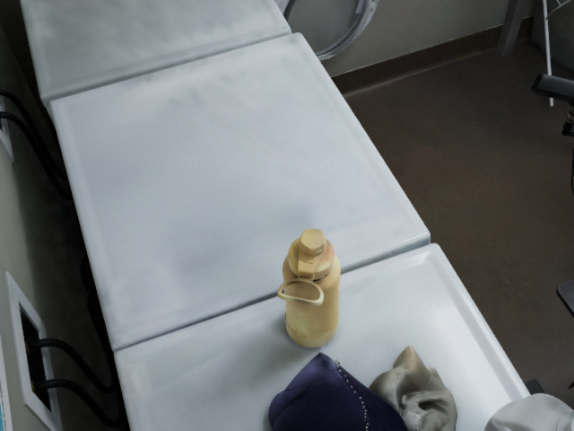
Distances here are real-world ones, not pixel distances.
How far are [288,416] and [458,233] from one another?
1.801 metres

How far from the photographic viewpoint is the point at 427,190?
2.813 m

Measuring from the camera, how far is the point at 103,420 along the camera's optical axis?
1.466 meters

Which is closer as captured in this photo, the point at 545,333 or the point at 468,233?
the point at 545,333

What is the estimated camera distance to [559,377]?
2.306 meters

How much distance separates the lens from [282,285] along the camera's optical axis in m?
0.986

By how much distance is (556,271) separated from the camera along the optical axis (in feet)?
8.389

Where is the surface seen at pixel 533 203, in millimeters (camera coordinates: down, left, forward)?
(-49, -1006, 2753)

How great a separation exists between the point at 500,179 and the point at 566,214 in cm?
29.5

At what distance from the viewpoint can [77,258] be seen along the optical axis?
7.544 feet

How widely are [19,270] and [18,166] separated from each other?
0.465 metres

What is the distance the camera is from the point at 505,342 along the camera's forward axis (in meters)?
2.391

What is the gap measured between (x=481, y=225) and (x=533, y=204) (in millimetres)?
250

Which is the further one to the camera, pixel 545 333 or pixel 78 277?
pixel 545 333

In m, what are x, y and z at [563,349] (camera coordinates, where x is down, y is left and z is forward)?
(0.471, -0.972, 2.367)

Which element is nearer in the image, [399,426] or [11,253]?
[399,426]

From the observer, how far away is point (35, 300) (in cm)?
143.4
